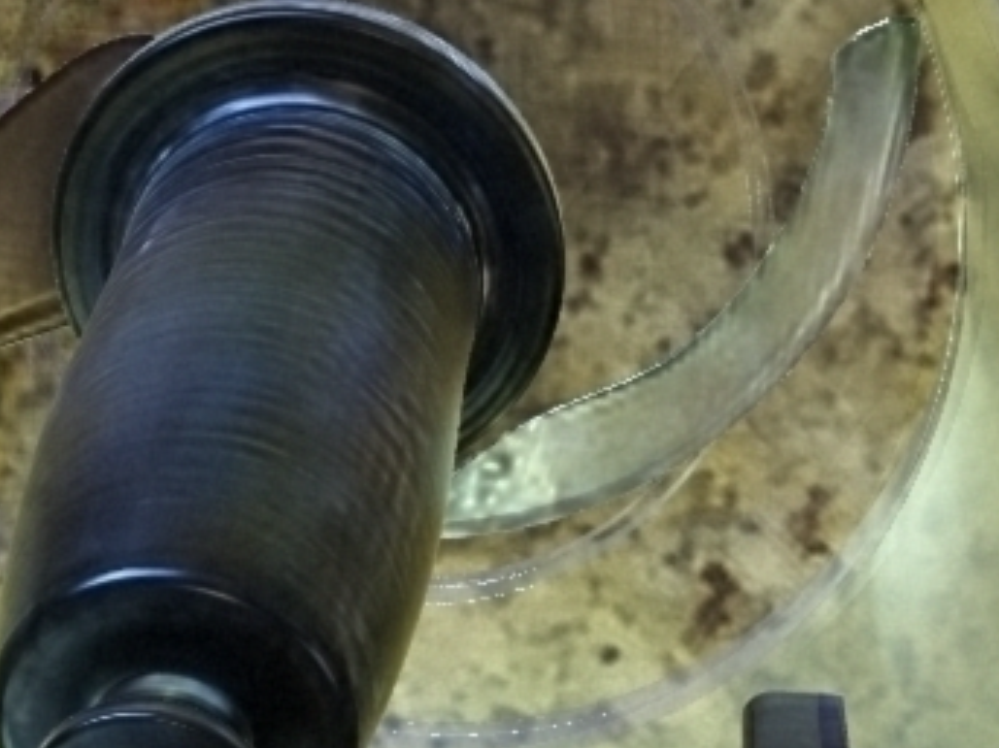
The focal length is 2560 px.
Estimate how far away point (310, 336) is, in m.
0.261
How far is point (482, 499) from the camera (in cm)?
34.0
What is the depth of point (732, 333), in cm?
32.8
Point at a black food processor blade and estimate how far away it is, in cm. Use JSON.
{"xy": [152, 676], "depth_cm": 22.8}
